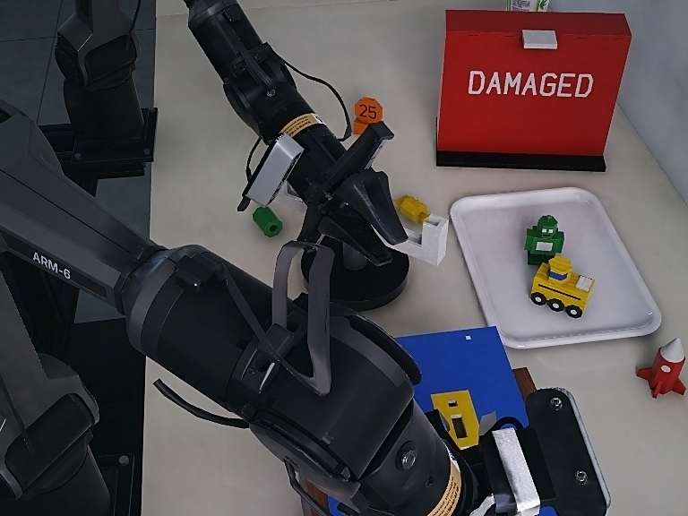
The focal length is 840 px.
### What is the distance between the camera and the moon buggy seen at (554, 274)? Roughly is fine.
37 inches

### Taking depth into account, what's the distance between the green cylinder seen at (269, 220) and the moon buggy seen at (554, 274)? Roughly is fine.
14 inches

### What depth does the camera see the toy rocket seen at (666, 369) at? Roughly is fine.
34 inches

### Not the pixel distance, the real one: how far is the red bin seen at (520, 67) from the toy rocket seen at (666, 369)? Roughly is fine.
17 inches

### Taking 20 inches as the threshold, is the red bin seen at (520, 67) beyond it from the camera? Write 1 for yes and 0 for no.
1

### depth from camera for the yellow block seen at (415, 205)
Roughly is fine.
42 inches

